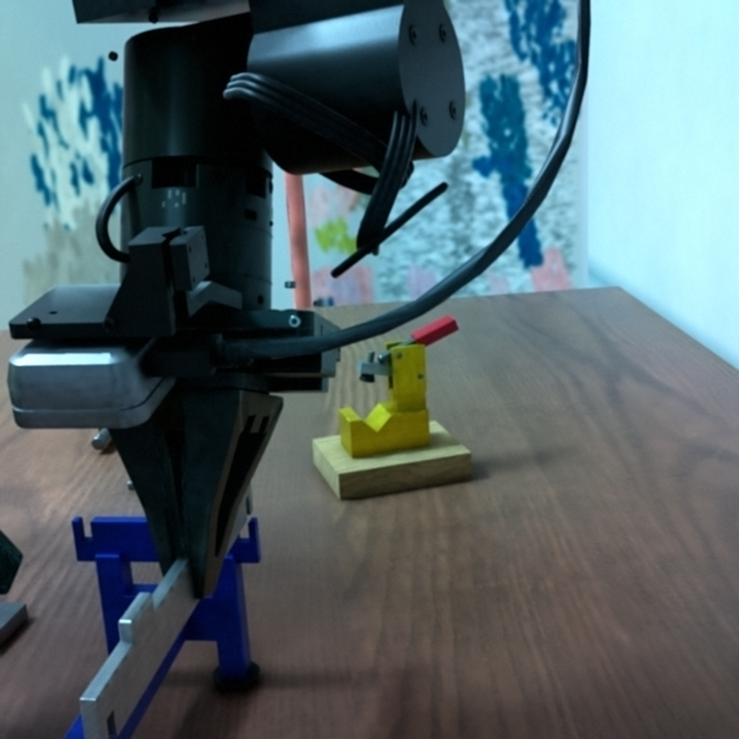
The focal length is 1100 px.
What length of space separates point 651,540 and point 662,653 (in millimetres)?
120

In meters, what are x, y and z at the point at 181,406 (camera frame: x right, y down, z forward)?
(-0.071, 0.014, 0.414)

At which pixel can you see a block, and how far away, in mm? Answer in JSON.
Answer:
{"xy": [418, 469], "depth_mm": 709}

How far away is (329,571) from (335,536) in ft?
0.145

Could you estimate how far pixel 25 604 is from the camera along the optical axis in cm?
56.9

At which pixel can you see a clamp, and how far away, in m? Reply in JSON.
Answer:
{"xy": [393, 432], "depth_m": 0.720}

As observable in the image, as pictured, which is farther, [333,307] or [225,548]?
[333,307]

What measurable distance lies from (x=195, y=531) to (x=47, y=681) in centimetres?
17.2

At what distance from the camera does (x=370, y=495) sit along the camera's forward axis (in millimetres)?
705

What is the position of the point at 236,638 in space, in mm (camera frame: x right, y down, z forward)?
(-59, 120, 491)

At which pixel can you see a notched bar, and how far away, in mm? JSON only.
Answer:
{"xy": [107, 715], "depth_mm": 320}

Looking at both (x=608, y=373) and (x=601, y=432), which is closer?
(x=601, y=432)

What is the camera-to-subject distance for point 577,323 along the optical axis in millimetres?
1096

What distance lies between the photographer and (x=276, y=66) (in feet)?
1.220

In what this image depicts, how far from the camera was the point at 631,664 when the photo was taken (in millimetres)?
500

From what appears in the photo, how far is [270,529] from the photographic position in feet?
2.176

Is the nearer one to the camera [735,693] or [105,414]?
[105,414]

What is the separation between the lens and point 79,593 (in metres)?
0.596

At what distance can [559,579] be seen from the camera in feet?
1.909

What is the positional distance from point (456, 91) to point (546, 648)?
26.6 cm
